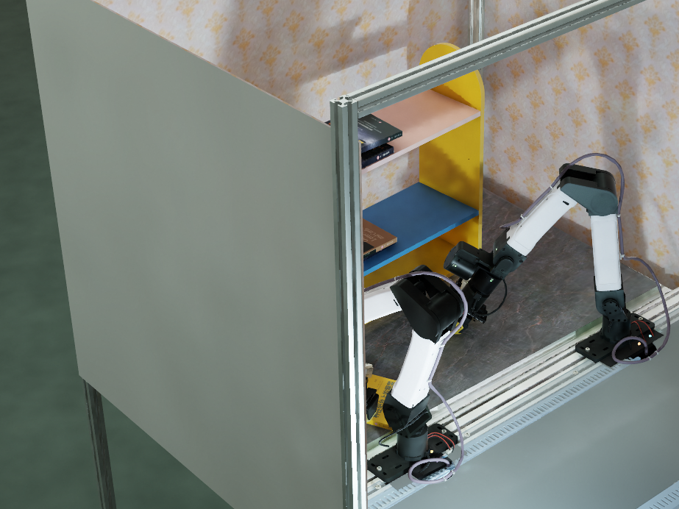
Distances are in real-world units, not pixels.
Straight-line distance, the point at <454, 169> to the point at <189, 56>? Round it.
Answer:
roughly 1.2 m
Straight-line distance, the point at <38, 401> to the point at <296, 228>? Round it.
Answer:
roughly 2.3 m
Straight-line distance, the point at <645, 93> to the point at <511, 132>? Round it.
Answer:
roughly 0.5 m
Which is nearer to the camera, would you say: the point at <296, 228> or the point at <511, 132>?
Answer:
the point at <296, 228>
